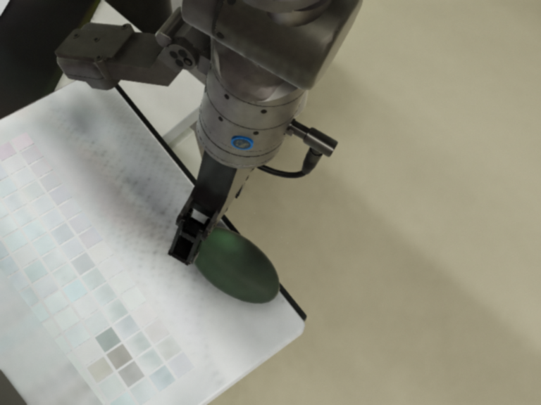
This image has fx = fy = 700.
Tell me how far into the scene the dark green ellipsoid near <249, 272> sits, measured from the camera. Reply in plain English.
60 cm.
Tell me how far into the scene the point at <192, 223> sits, measured from the camera. Reply in plain English.
52 cm.
Tell me how far into the scene the point at <179, 295> sits, measured from the camera. Reply in plain English.
62 cm.
Tell me how far into the scene the point at <234, 70> sits, measured from the camera. Reply in plain English.
37 cm.
Tell me how far into the scene the point at <108, 332> sits, measured from the camera. Reply in plain English.
60 cm.
Tell me how far into the scene the point at <161, 384> sits, measured from the camera. Reply in plain English.
58 cm.
Range to the point at <258, 351>? Reply in plain English.
I'd say 59 cm.
